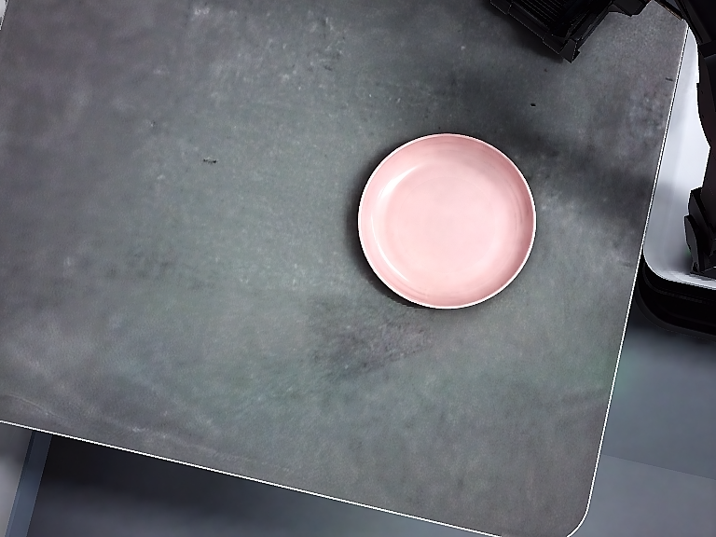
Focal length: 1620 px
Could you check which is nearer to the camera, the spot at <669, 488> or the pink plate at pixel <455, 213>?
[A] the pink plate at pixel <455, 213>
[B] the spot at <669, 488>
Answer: A
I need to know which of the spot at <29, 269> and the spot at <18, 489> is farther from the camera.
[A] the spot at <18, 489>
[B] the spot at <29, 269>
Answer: A
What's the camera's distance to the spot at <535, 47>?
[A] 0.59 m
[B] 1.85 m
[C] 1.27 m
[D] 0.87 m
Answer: B
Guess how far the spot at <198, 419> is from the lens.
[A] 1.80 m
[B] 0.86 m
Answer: A
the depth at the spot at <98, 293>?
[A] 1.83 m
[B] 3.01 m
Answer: A
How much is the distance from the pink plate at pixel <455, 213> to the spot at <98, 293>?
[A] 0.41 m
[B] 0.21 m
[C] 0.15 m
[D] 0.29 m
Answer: A
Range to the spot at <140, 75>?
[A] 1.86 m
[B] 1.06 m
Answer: A
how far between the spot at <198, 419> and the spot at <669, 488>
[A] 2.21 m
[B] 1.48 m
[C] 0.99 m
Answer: C
